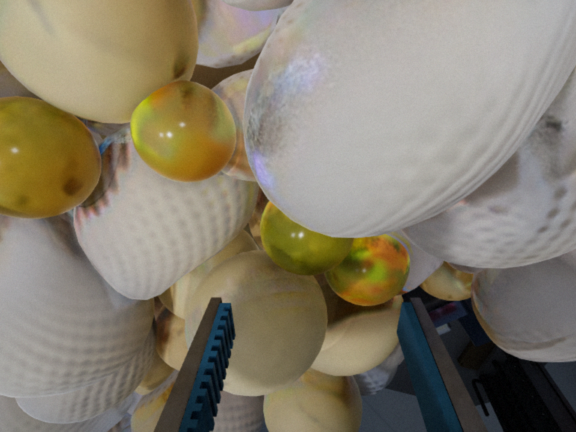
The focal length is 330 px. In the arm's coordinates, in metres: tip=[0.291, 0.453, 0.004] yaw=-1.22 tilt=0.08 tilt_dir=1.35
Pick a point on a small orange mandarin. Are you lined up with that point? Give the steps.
Small orange mandarin: at (192, 127)
Where the gripper would land: (319, 250)
Error right in the image ≈ -0.051 m
Error up in the image ≈ 0.060 m
Image right, in the arm's axes = (cos(yaw), sin(yaw)) = (cos(-1.22), sin(-1.22)) = (0.344, -0.939)
Image up, in the arm's axes = (-sin(yaw), cos(yaw)) = (0.939, 0.344)
Move = error right * image right + error up * image up = -0.051 * (0.344, -0.939) + 0.060 * (0.939, 0.344) = (0.039, 0.069) m
New position = tip + move = (0.291, 0.453) + (0.039, 0.069) = (0.330, 0.522) m
Distance to move = sqrt(0.039^2 + 0.069^2) = 0.079 m
Lined up (within 0.02 m)? 0.079 >= 0.02, so no
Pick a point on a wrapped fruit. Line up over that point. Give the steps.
Wrapped fruit: at (19, 340)
Where the gripper would land: (319, 250)
Error right in the image ≈ -0.143 m
Error up in the image ≈ -0.037 m
Image right, in the arm's axes = (cos(yaw), sin(yaw)) = (cos(-1.22), sin(-1.22)) = (0.344, -0.939)
Image up, in the arm's axes = (-sin(yaw), cos(yaw)) = (0.939, 0.344)
Move = error right * image right + error up * image up = -0.143 * (0.344, -0.939) + (-0.037) * (0.939, 0.344) = (-0.084, 0.122) m
New position = tip + move = (0.291, 0.453) + (-0.084, 0.122) = (0.207, 0.575) m
Distance to move = sqrt((-0.084)^2 + 0.122^2) = 0.148 m
Already lined up (within 0.02 m)? 0.148 >= 0.02, so no
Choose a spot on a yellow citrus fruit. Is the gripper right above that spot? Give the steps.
Yellow citrus fruit: at (17, 166)
Where the gripper would land: (319, 250)
Error right in the image ≈ -0.113 m
Error up in the image ≈ 0.049 m
Image right, in the arm's axes = (cos(yaw), sin(yaw)) = (cos(-1.22), sin(-1.22)) = (0.344, -0.939)
Image up, in the arm's axes = (-sin(yaw), cos(yaw)) = (0.939, 0.344)
Move = error right * image right + error up * image up = -0.113 * (0.344, -0.939) + 0.049 * (0.939, 0.344) = (0.007, 0.123) m
New position = tip + move = (0.291, 0.453) + (0.007, 0.123) = (0.298, 0.576) m
Distance to move = sqrt(0.007^2 + 0.123^2) = 0.123 m
Lined up (within 0.02 m)? 0.123 >= 0.02, so no
